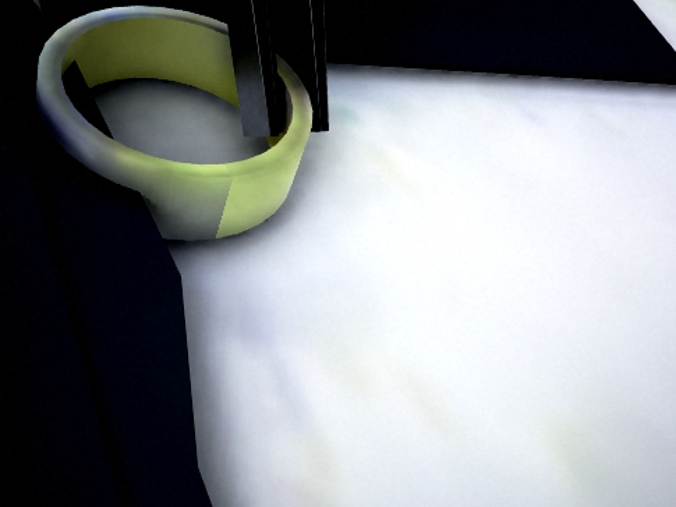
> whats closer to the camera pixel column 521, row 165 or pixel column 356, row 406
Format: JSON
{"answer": "pixel column 356, row 406"}
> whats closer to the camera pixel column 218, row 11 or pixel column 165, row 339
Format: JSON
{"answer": "pixel column 165, row 339"}
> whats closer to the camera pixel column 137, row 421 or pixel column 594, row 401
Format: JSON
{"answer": "pixel column 137, row 421"}
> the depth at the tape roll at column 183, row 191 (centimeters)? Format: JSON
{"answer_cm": 31.3}
